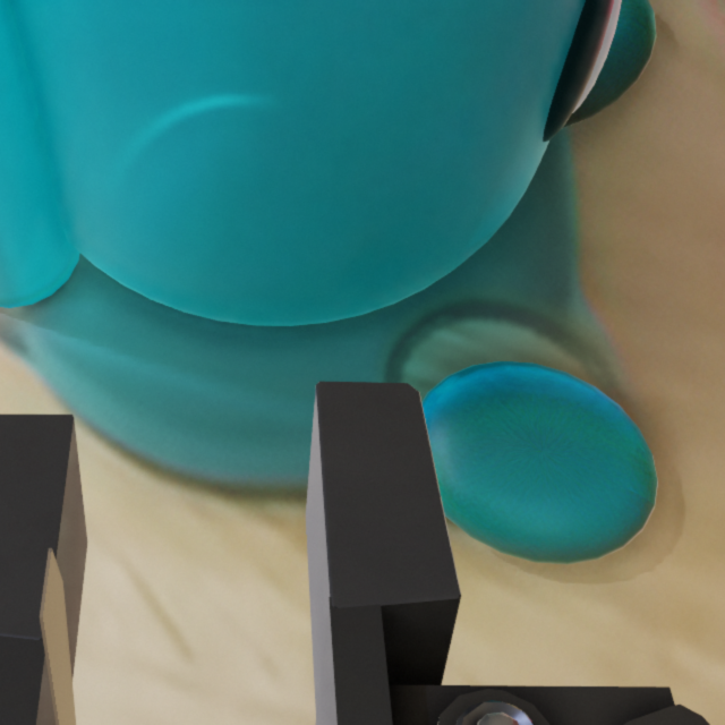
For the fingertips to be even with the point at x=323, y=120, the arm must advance 86 millimetres.
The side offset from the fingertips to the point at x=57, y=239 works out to 29 millimetres to the left.
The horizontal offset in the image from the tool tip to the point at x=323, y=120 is 15 millimetres to the right.
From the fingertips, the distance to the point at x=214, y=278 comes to 121 millimetres.
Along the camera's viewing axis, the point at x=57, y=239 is 229 millimetres out.
